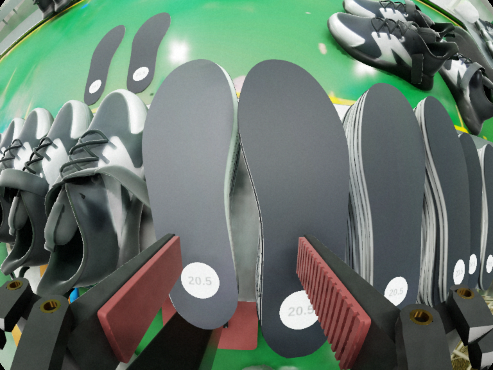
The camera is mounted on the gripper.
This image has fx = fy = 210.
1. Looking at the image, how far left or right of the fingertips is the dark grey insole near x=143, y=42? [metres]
Left: 0.188 m.
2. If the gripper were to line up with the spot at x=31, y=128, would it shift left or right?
Left.
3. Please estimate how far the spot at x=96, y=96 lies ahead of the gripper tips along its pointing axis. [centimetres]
~18.1 cm.
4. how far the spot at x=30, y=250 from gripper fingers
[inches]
~9.1 in.
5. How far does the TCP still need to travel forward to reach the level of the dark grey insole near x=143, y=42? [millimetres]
~208 mm.
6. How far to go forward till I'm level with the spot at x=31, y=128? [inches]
~3.6 in.
